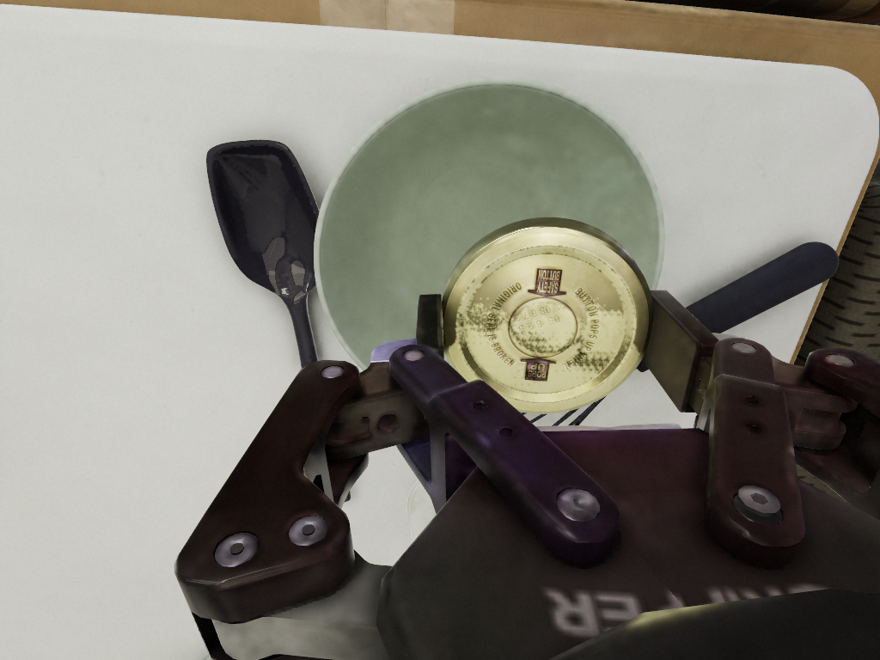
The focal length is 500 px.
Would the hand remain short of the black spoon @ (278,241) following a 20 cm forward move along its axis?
No
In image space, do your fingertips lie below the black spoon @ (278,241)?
Yes.
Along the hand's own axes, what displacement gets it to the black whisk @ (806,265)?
Measured from the fingertips in the gripper's frame, the black whisk @ (806,265) lies 16.8 cm to the right, 2.2 cm down and 10.4 cm forward.
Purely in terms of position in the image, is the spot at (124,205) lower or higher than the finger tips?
The spot at (124,205) is higher in the image.
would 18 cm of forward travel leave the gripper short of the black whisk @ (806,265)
No
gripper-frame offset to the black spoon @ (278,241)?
Move the gripper 12.2 cm to the left, 1.1 cm down and 11.5 cm forward.
